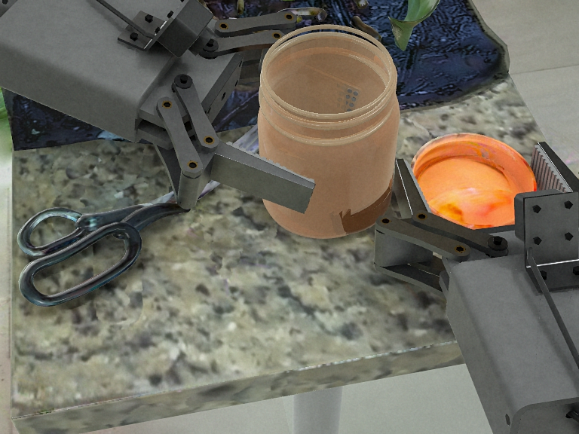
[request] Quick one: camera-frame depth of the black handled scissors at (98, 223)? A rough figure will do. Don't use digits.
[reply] fifty-one centimetres
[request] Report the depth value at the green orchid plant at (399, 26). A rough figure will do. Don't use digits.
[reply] fifty-four centimetres
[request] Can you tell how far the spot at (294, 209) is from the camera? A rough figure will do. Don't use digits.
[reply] forty-eight centimetres
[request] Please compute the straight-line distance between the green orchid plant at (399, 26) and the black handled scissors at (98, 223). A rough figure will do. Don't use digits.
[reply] twenty-two centimetres
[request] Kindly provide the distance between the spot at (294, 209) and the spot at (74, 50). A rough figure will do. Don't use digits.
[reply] fifteen centimetres
